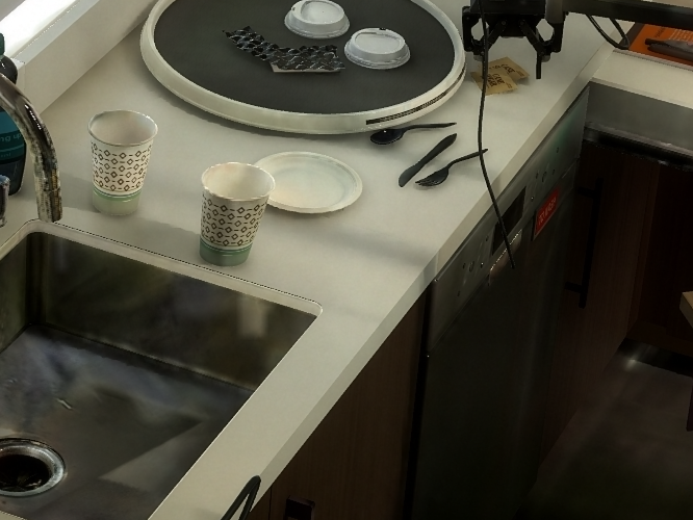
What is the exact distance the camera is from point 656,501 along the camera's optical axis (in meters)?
4.861

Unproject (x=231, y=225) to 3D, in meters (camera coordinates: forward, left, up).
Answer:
(3.706, 0.142, 0.043)

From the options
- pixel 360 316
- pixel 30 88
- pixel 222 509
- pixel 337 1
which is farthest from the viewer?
pixel 337 1

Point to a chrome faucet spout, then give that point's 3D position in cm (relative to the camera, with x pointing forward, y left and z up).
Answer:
[17, 110], at (336.7, 36.9, 16.7)

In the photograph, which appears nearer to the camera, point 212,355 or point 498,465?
point 212,355

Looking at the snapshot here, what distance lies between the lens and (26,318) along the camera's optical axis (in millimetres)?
3893

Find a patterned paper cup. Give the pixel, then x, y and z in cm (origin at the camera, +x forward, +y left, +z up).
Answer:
(114, 180), at (380.1, 29.3, 10.1)

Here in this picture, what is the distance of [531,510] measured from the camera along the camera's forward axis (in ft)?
15.806

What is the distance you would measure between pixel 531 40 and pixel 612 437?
1.065 metres

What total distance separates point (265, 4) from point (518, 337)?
1.978ft

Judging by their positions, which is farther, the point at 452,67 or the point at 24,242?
the point at 452,67

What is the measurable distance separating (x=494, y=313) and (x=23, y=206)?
0.722 m

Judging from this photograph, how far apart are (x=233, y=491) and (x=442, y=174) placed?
2.472ft

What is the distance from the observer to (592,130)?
4393mm

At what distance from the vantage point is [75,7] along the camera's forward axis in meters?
4.092

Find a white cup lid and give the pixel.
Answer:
(393, 51)

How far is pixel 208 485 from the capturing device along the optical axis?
3.375 m

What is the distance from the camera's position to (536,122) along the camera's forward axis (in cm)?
411.8

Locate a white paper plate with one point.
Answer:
(307, 183)

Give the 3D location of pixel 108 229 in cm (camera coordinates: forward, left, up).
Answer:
(380.8, 30.1, 3.9)

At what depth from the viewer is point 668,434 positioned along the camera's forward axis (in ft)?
16.474
